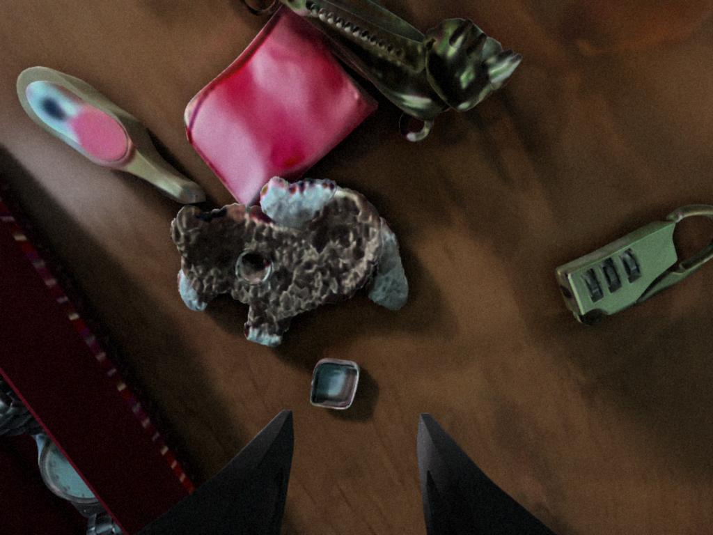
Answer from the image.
By how much, and which way, is the green combination padlock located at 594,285 off to the side of the gripper? Right 75 mm.
By how much, and which way, is pixel 683,118 off to the side of the gripper? Right 102 mm.
By how much, and which way, is the pink pouch off to the side of the gripper? Left 22 mm.
By how much, and which way, is pixel 79,256 off to the side of the gripper? Left 99 mm.
By how much, and which way, is pixel 466,398 off to the side of the gripper? Right 43 mm.
How far is the pink pouch in front of your fingers, counting only the direction they point? 26 mm.
